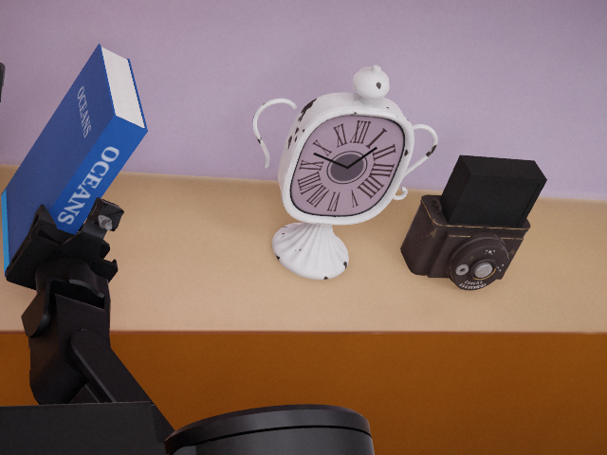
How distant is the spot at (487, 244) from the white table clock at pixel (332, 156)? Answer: 25.9 cm.
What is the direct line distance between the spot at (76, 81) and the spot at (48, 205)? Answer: 16.8 cm.
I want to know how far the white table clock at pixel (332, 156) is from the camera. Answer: 116.2 cm.
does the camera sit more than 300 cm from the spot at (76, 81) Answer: Nope.
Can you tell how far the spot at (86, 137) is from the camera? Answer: 102.0 cm.
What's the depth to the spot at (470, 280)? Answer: 129.8 cm.
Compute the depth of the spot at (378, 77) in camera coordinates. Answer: 110.5 cm.
